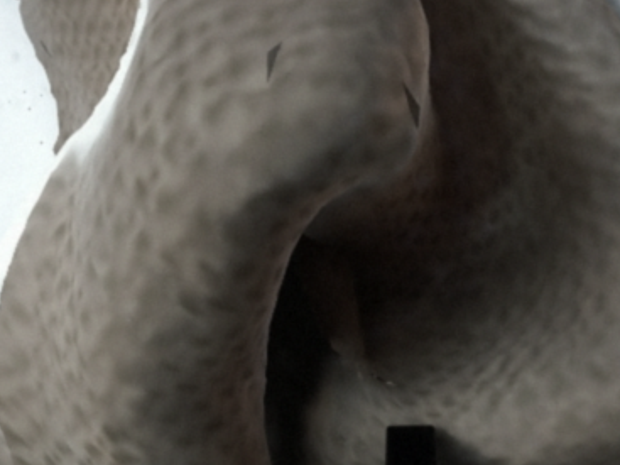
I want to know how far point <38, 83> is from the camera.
Approximately 26.7 cm
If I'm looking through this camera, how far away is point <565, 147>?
Approximately 16.2 cm
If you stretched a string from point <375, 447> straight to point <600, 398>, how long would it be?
Approximately 3.5 cm
